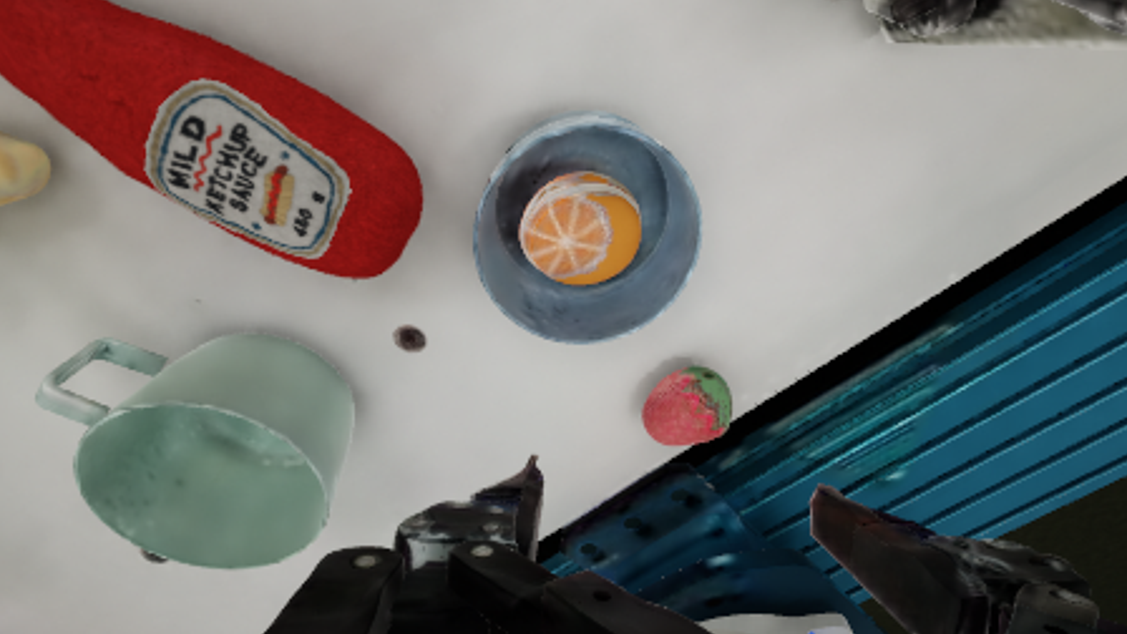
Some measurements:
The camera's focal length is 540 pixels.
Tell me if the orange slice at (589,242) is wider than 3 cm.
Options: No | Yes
Yes
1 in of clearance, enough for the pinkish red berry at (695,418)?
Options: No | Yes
No
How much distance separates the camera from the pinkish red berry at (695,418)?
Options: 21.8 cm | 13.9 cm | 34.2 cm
34.2 cm
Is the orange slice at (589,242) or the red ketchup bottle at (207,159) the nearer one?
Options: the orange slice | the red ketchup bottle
the red ketchup bottle
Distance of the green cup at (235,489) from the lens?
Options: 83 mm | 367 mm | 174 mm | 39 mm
367 mm
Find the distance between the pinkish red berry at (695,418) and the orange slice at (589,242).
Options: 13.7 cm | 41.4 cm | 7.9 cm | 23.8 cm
13.7 cm
